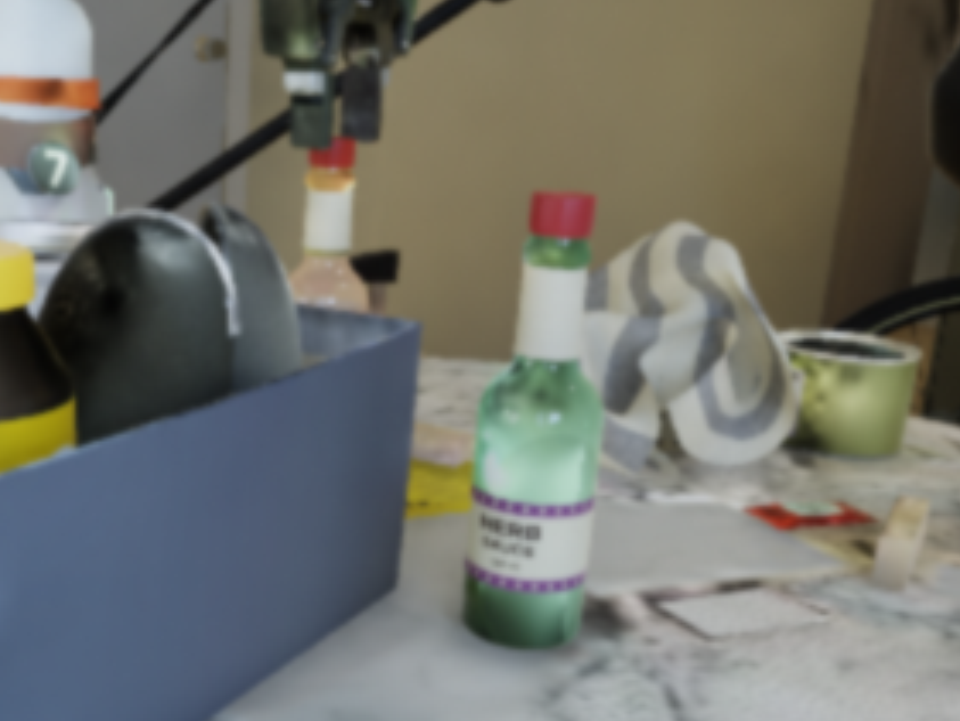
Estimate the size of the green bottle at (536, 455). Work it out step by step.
Actual size ≈ 15.8 cm
Opposite edges: (515, 648), (560, 240)
Size in the image = √((560 − 515)² + (648 − 240)²) = 410 px
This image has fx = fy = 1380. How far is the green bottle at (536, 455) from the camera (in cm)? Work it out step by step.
Depth = focal length × actual size / size in the image = 1380 × 15.8 / 410 = 53.2 cm
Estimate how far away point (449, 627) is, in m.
0.56
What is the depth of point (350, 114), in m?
0.74
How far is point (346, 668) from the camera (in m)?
0.52
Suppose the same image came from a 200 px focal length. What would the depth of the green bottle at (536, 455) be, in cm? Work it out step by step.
Depth = focal length × actual size / size in the image = 200 × 15.8 / 410 = 7.7 cm
